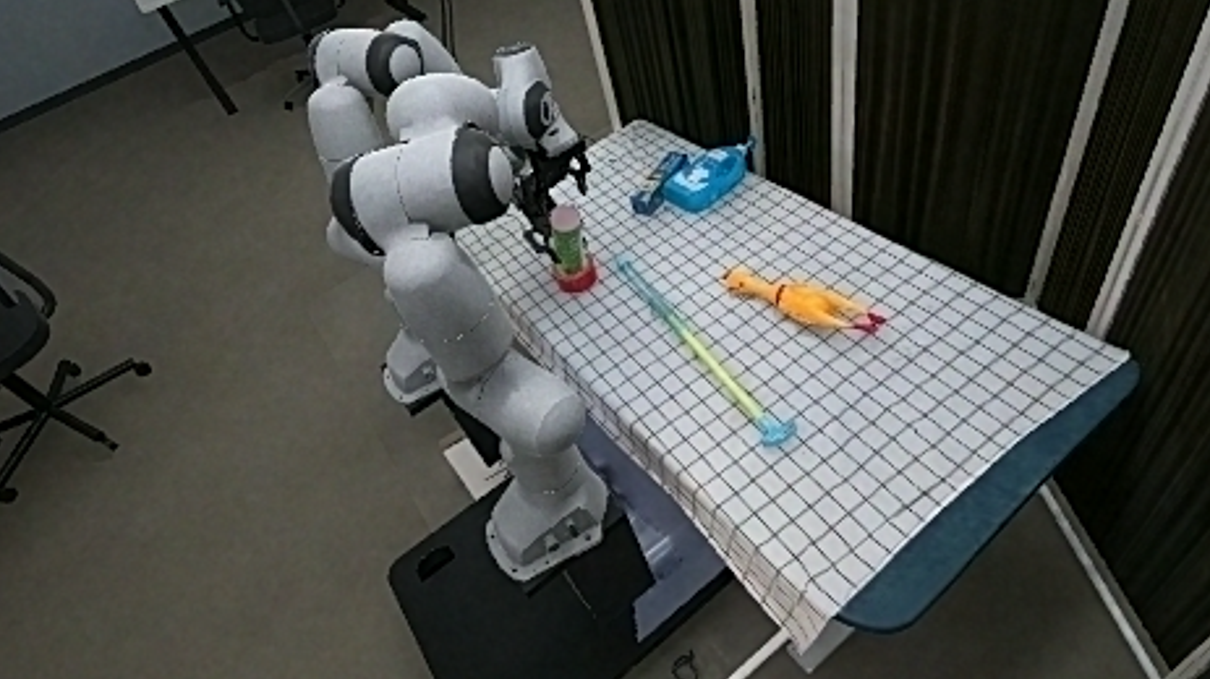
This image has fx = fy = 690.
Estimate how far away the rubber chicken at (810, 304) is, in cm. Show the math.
Real size: about 33.5 cm
Edges: (726, 274), (877, 328)
Size in the image = sqrt((877 - 726)^2 + (328 - 274)^2) = 160 px
Depth = focal length * real size / size in the image = 690 * 33.5 / 160 = 144.5 cm
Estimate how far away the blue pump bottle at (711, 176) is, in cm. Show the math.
Real size: about 22.8 cm
Edges: (673, 203), (744, 154)
Size in the image = sqrt((744 - 673)^2 + (203 - 154)^2) = 86 px
Depth = focal length * real size / size in the image = 690 * 22.8 / 86 = 182.9 cm
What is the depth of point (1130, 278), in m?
1.194
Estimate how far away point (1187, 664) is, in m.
1.248
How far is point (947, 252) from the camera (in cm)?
190.2
